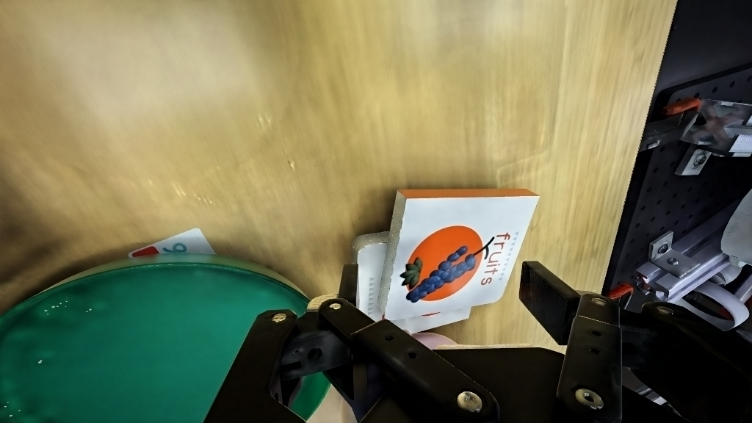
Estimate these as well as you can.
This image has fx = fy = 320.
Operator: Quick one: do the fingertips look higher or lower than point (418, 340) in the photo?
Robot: higher
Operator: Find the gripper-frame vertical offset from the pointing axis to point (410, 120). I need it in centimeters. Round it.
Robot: up 8 cm
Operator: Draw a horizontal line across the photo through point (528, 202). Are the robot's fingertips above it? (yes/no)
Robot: no
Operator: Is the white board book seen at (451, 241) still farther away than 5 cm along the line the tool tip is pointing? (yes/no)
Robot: no
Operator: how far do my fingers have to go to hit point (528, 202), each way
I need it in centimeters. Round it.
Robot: right 7 cm, up 2 cm, forward 5 cm
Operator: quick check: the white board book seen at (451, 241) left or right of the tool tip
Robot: right
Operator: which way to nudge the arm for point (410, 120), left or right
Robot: left
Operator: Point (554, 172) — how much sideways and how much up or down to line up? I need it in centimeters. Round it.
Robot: right 11 cm, up 4 cm
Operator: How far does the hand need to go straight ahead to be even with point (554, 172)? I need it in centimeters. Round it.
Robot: approx. 9 cm
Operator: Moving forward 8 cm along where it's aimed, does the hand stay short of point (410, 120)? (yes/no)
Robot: no
